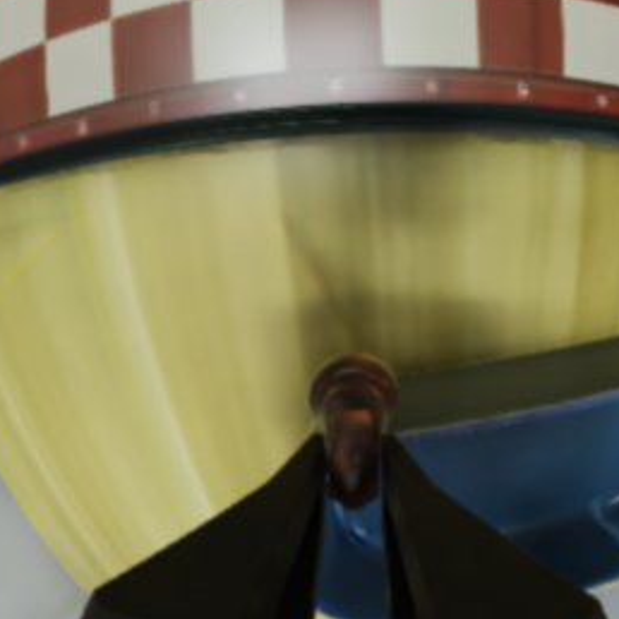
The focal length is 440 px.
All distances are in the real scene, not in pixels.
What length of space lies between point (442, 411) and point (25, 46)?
24.2 centimetres

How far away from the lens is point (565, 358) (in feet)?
0.60

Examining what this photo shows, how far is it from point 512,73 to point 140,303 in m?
0.20

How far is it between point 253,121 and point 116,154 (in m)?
0.06

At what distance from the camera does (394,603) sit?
7.8 centimetres

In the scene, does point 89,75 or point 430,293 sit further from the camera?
point 430,293

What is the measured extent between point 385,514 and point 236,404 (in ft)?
0.49

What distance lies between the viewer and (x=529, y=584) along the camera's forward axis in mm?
40

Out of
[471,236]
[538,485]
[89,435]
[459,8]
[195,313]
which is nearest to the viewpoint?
[459,8]

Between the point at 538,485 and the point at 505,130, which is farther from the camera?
the point at 538,485

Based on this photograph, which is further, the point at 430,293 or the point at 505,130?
the point at 430,293

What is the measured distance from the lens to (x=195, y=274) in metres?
0.20

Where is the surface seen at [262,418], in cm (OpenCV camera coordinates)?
(-2.6, 5.9, 23.4)

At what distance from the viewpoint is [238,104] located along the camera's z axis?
0.489 feet

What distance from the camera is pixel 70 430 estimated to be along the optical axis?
25.6 cm

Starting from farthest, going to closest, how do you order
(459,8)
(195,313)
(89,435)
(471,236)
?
(89,435) → (195,313) → (471,236) → (459,8)

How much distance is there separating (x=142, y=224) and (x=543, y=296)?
0.640ft

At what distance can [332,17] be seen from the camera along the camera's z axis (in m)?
0.13

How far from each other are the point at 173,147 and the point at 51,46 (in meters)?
0.08

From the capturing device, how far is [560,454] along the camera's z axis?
0.734 ft

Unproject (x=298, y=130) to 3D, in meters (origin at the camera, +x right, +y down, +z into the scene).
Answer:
(-0.005, -0.065, 0.152)

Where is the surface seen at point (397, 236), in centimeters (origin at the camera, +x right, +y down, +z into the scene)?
(3.8, -3.2, 18.8)

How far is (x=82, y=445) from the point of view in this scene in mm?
260
